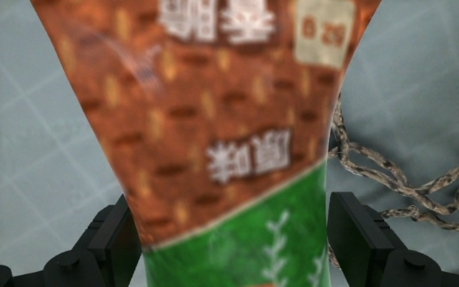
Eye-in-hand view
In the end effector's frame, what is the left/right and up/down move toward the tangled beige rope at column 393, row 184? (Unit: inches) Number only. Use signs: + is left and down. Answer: -3.6, 0.6
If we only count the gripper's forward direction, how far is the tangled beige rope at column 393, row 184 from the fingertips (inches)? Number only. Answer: 2.2
